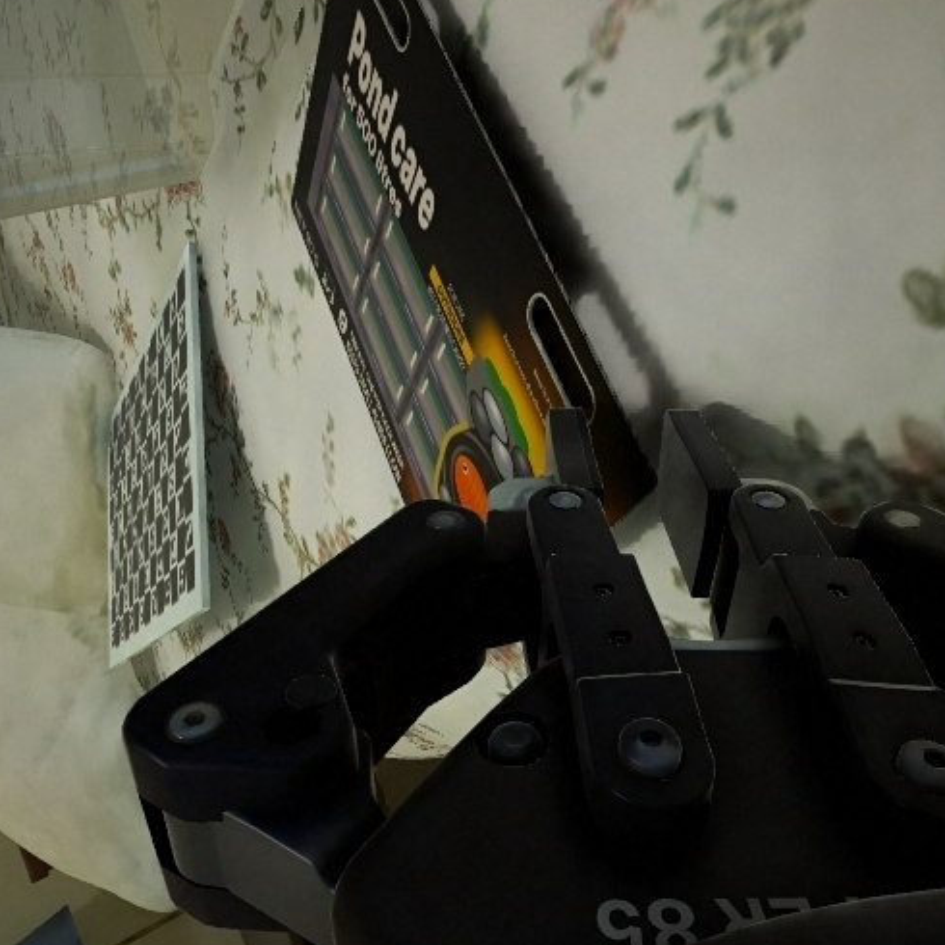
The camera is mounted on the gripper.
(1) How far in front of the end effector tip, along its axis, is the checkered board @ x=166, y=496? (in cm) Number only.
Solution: 27.3
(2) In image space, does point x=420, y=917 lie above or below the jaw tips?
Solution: Below
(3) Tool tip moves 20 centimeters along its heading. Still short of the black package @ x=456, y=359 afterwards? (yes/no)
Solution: No
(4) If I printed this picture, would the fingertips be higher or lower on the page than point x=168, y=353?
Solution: Lower
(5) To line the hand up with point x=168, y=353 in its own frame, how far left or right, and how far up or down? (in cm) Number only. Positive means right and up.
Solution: [-21.0, -8.6]
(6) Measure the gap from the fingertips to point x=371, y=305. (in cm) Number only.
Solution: 13.1
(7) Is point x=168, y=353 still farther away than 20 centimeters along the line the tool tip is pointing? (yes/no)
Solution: Yes
